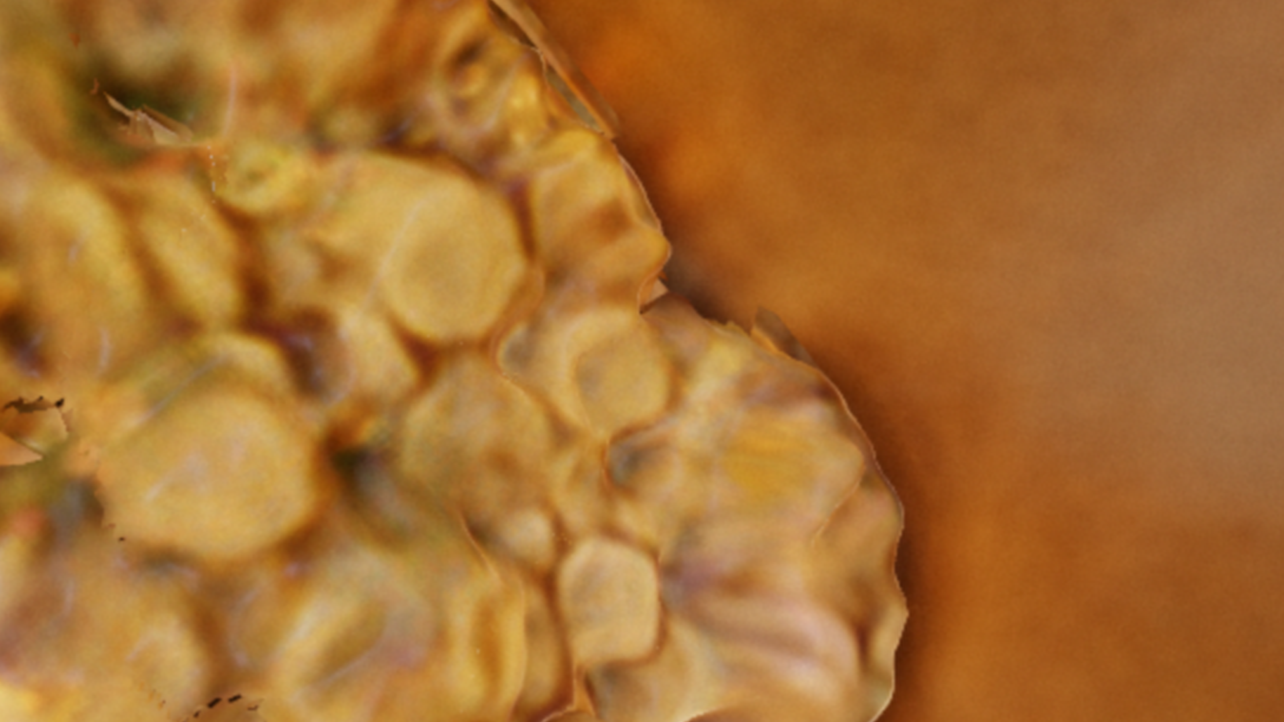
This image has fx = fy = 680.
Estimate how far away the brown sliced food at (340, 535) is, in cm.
10.1
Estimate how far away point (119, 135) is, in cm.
11.2
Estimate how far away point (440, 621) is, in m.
0.100
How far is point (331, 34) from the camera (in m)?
0.116
